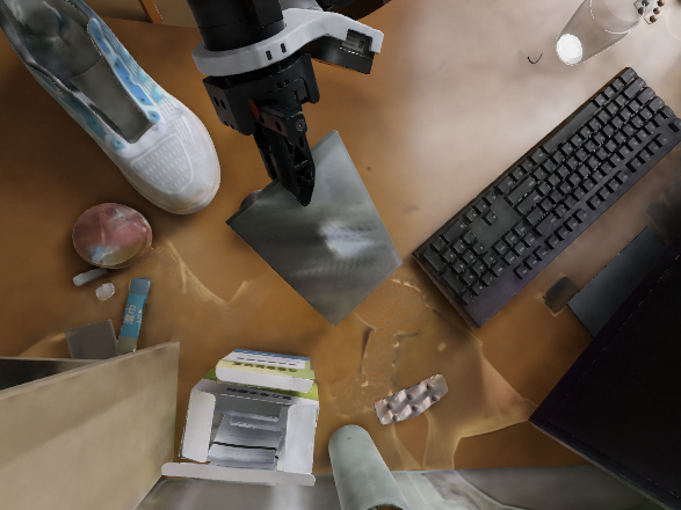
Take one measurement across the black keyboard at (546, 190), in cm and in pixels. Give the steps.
Physical span ~ 13.3 cm
Edges: (518, 158), (583, 231)
Span in pixels = sqrt((583 - 518)**2 + (231 - 158)**2) = 98 px
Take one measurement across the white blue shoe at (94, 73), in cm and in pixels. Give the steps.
Physical span ~ 8.8 cm
Edges: (60, 105), (124, 47)
Span in pixels = sqrt((124 - 60)**2 + (105 - 47)**2) = 86 px
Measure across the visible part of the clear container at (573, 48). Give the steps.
Physical span ~ 6.8 cm
Edges: (584, 0), (622, 38)
Span in pixels = sqrt((622 - 584)**2 + (38 - 0)**2) = 54 px
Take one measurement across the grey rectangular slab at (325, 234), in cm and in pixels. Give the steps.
Physical span ~ 10.8 cm
Edges: (279, 274), (369, 197)
Span in pixels = sqrt((369 - 279)**2 + (274 - 197)**2) = 118 px
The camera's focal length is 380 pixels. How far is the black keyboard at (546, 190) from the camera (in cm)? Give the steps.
Depth = focal length * physical span / span in pixels = 380 * 13.3 / 98 = 51.6 cm
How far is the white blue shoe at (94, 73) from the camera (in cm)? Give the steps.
Depth = focal length * physical span / span in pixels = 380 * 8.8 / 86 = 38.9 cm
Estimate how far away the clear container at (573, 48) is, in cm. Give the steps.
Depth = focal length * physical span / span in pixels = 380 * 6.8 / 54 = 47.9 cm
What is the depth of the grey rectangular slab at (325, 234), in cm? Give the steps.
Depth = focal length * physical span / span in pixels = 380 * 10.8 / 118 = 34.8 cm
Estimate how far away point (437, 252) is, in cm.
49.9
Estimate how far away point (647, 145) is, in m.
0.536
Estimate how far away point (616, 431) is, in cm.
34.4
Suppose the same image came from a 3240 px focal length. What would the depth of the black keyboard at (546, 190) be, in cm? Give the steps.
Depth = focal length * physical span / span in pixels = 3240 * 13.3 / 98 = 439.7 cm
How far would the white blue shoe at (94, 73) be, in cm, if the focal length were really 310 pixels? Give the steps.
Depth = focal length * physical span / span in pixels = 310 * 8.8 / 86 = 31.7 cm
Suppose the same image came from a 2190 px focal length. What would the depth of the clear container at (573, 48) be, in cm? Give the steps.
Depth = focal length * physical span / span in pixels = 2190 * 6.8 / 54 = 275.8 cm
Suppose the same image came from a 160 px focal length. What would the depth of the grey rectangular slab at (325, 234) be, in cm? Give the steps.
Depth = focal length * physical span / span in pixels = 160 * 10.8 / 118 = 14.6 cm
